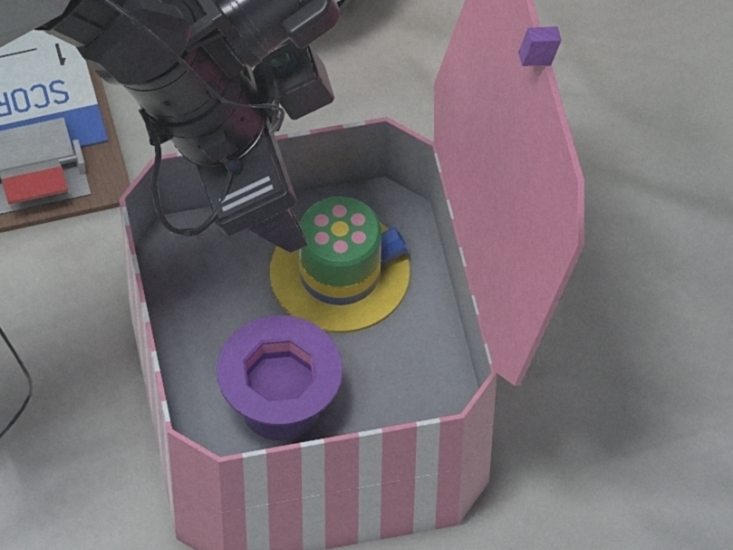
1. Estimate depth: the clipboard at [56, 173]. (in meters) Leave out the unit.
2.37
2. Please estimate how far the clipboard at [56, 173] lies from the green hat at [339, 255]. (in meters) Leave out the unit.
0.24
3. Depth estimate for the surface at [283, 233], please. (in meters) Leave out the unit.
2.13
